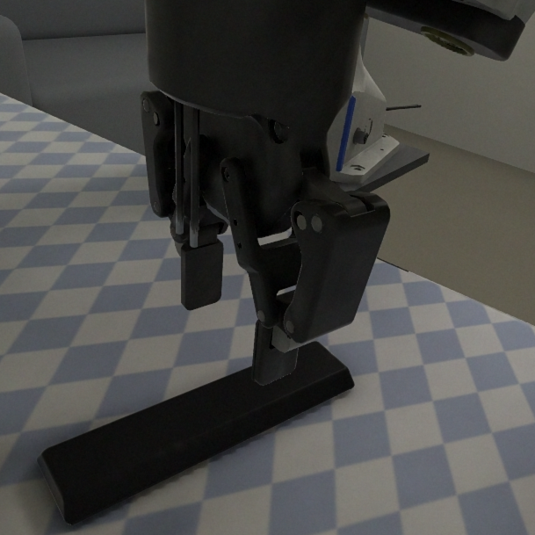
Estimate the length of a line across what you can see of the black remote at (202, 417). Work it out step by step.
Real size ≈ 16.3 cm
Edges: (51, 491), (333, 355)
Apparent size = sqrt((333 - 51)^2 + (491 - 355)^2) = 313 px
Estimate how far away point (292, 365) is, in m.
0.259
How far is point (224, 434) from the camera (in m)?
0.276
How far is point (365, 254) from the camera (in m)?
0.194
